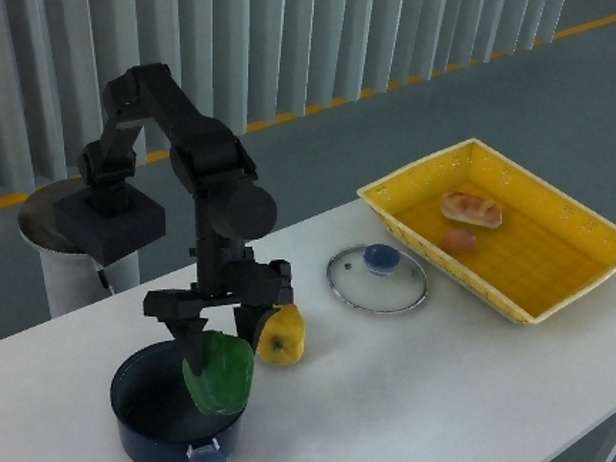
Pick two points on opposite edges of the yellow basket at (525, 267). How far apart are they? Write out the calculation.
Real size ≈ 40.9 cm
Opposite edges: (396, 169), (591, 290)
Apparent size = √((591 − 396)² + (290 − 169)²) = 229 px
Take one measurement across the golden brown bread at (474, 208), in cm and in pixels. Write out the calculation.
Real size ≈ 11.5 cm
Opposite edges: (439, 201), (501, 215)
Apparent size = √((501 − 439)² + (215 − 201)²) = 64 px
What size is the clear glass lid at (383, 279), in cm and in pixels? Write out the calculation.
Real size ≈ 17.2 cm
Opposite edges: (326, 279), (427, 279)
Apparent size = 427 − 326 = 101 px
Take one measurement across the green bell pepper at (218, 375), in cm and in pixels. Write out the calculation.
Real size ≈ 9.7 cm
Opposite edges: (218, 331), (218, 413)
Apparent size = 413 − 331 = 82 px
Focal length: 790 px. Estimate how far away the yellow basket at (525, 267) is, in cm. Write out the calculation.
Depth = focal length × real size / apparent size = 790 × 40.9 / 229 = 141.1 cm
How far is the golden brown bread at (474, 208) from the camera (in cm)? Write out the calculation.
Depth = focal length × real size / apparent size = 790 × 11.5 / 64 = 142.0 cm
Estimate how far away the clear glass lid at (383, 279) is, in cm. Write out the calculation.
Depth = focal length × real size / apparent size = 790 × 17.2 / 101 = 134.5 cm
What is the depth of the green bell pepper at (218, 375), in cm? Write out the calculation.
Depth = focal length × real size / apparent size = 790 × 9.7 / 82 = 93.5 cm
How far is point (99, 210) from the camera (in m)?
1.386
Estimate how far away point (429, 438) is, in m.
1.093
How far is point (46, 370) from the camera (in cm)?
110.8
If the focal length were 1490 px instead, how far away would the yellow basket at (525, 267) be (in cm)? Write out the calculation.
Depth = focal length × real size / apparent size = 1490 × 40.9 / 229 = 266.1 cm
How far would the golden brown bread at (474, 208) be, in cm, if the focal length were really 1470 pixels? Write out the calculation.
Depth = focal length × real size / apparent size = 1470 × 11.5 / 64 = 264.1 cm
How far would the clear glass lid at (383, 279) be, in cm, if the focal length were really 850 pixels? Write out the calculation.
Depth = focal length × real size / apparent size = 850 × 17.2 / 101 = 144.8 cm
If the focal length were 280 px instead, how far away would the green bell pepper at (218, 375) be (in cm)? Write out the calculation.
Depth = focal length × real size / apparent size = 280 × 9.7 / 82 = 33.1 cm
